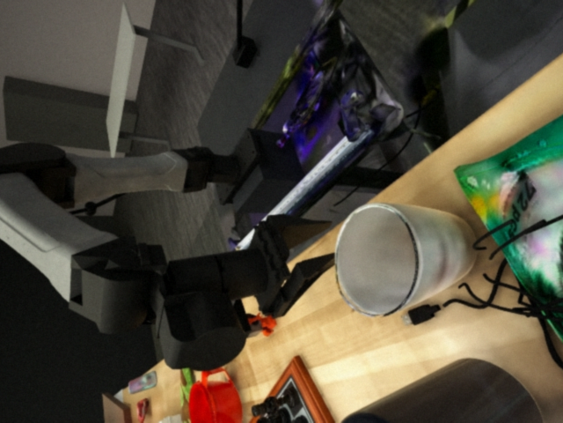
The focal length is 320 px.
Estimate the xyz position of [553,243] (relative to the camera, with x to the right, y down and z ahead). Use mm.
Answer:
(210, 25, 251)

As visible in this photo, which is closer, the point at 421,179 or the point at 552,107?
the point at 552,107

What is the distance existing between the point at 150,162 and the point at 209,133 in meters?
0.695

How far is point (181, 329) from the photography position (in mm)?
282

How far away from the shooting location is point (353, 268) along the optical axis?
33.5cm

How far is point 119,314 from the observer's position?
12.05 inches

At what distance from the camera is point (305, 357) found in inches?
21.65

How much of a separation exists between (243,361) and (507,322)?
564 mm

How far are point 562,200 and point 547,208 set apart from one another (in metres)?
0.011

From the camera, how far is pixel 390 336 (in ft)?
1.359

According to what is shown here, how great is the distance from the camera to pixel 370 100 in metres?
0.613

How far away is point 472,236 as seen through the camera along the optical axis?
322 millimetres

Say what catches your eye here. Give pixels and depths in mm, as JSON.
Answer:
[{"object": "white cup", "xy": [380, 249], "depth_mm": 358}]

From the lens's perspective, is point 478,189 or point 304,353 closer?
point 478,189

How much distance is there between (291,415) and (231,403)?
21.9 cm

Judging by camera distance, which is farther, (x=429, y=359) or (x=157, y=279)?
(x=429, y=359)

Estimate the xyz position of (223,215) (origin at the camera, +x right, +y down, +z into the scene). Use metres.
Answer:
(-0.204, 0.014, 1.129)

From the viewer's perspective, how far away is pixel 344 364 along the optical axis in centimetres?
47.8
